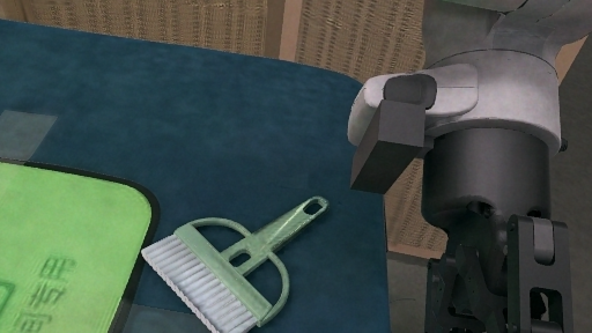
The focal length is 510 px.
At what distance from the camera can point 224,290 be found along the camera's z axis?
37.6cm

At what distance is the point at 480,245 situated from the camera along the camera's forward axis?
282 mm

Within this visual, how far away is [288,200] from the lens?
46.2 centimetres

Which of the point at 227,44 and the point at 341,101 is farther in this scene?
the point at 227,44

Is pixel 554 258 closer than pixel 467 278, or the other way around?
pixel 554 258

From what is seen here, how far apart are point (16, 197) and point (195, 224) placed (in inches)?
5.97

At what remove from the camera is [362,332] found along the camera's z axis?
0.376 meters

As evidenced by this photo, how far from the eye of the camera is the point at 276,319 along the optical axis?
375 millimetres

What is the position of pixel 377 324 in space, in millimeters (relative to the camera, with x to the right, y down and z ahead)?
(61, 119, 382)

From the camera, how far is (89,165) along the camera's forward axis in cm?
46.4

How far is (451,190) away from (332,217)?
6.93 inches

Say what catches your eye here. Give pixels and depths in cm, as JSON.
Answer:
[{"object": "light green brush", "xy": [182, 271], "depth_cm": 38.3}]

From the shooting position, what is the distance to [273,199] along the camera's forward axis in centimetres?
46.1

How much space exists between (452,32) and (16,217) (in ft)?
1.178

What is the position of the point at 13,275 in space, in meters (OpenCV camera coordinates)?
(-0.207, 0.080, 0.372)

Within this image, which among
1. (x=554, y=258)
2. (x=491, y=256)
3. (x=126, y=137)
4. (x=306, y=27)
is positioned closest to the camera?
(x=554, y=258)

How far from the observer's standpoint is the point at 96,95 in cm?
53.9

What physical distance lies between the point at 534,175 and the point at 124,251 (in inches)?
11.78
